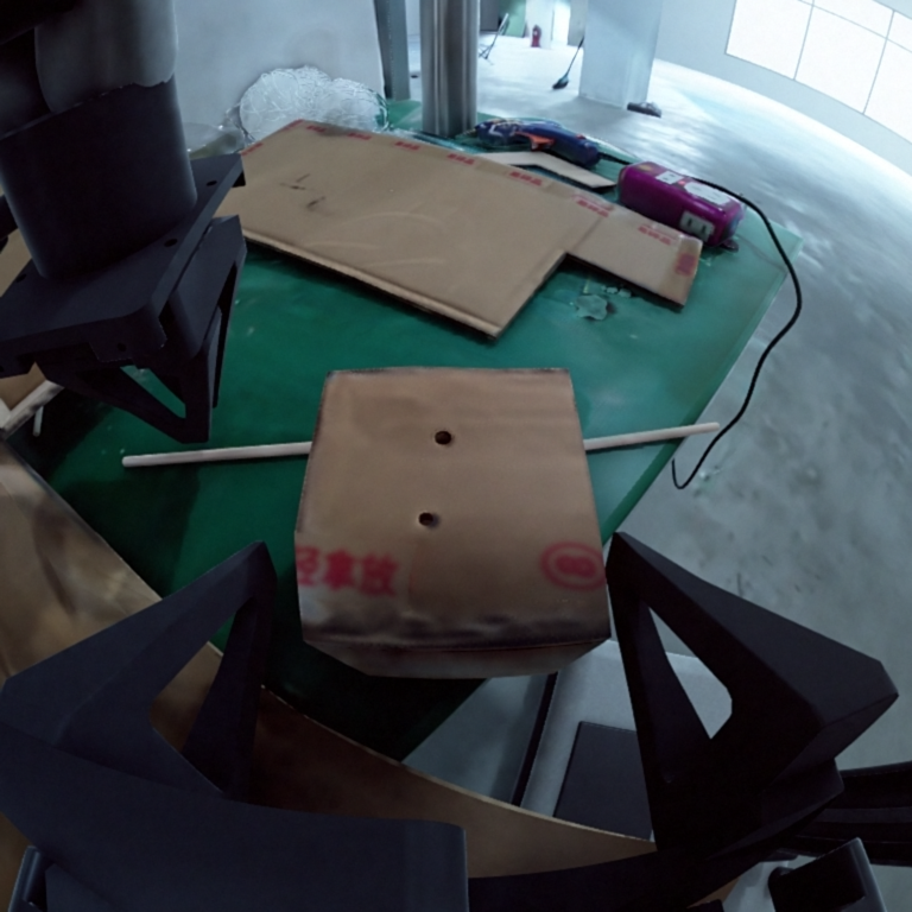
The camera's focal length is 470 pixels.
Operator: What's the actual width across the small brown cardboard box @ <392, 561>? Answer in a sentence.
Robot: Measured across, the small brown cardboard box @ <392, 561> comes to 7.1 centimetres.
